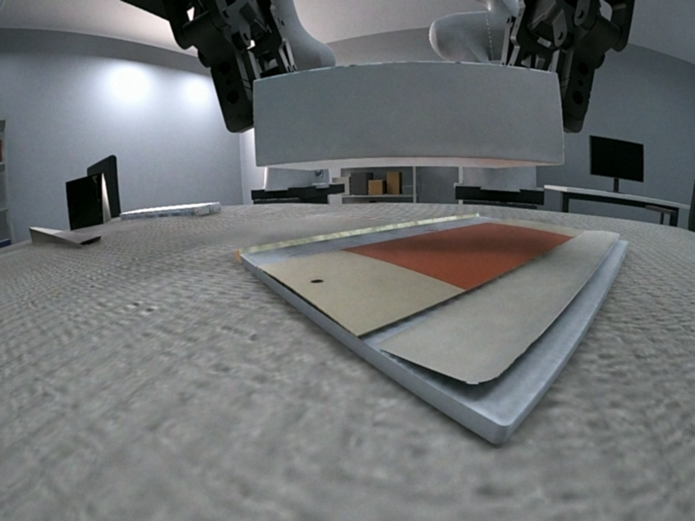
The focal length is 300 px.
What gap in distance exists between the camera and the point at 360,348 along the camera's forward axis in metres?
0.064

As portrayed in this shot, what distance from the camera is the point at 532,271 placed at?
9.7cm

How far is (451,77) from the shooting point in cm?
9.9

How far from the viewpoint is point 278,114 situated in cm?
11.5

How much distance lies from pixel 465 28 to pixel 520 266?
1.892 feet

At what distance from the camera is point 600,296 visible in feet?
0.240

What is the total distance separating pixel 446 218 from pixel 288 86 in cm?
16.0

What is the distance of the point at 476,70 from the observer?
3.80 inches

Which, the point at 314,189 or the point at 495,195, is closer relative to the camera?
the point at 495,195

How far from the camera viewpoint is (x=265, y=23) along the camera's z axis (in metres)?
0.146

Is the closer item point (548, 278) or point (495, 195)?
point (548, 278)

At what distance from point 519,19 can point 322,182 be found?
681 millimetres

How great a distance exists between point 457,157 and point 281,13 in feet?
2.317

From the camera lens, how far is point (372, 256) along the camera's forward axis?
0.119 meters

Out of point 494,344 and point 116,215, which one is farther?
point 116,215

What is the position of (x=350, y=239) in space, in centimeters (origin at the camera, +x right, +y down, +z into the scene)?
(0.2, -1.1, 16.6)

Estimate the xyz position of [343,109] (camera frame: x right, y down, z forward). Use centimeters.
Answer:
(-0.2, -6.0, 11.0)
